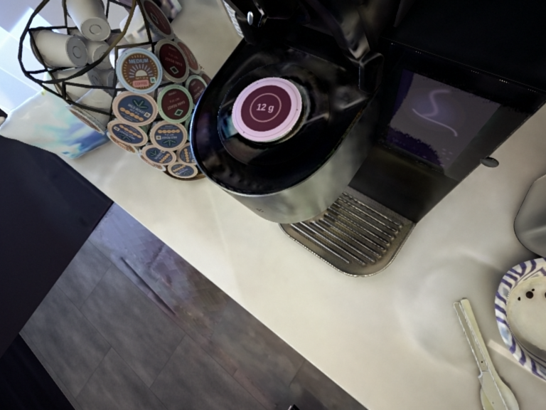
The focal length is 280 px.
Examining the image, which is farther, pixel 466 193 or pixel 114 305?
pixel 114 305

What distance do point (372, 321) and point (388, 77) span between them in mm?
350

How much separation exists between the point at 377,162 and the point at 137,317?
156.6 cm

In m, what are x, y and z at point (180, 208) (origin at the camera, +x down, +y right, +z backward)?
(0.006, -0.180, -0.549)

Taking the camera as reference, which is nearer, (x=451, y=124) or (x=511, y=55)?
(x=511, y=55)

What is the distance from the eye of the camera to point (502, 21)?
0.14 meters

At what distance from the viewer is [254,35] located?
21.7 centimetres

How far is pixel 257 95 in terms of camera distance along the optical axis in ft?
0.66

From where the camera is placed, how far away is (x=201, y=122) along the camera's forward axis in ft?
0.72

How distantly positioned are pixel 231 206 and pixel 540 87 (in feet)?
1.47

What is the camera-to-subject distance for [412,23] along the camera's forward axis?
0.492 feet

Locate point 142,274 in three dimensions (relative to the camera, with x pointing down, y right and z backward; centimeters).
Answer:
(37.5, -70.4, -153.4)

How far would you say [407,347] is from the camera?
38.6cm

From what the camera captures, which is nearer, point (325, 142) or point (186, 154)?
point (325, 142)

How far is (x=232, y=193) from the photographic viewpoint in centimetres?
19.4

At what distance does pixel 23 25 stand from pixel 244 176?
3.728 ft

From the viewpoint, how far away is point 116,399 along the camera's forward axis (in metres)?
1.39

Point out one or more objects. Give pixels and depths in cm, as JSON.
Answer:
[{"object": "coffee pod", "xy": [140, 80], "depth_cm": 33.2}]
